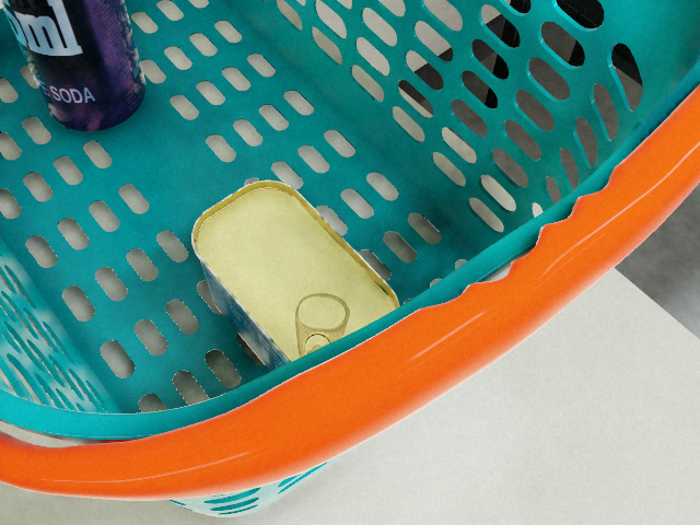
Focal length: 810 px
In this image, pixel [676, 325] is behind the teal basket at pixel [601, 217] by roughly 20.7 centimeters.
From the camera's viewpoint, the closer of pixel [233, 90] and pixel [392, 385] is pixel [392, 385].
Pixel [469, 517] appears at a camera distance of 35.3 centimeters.
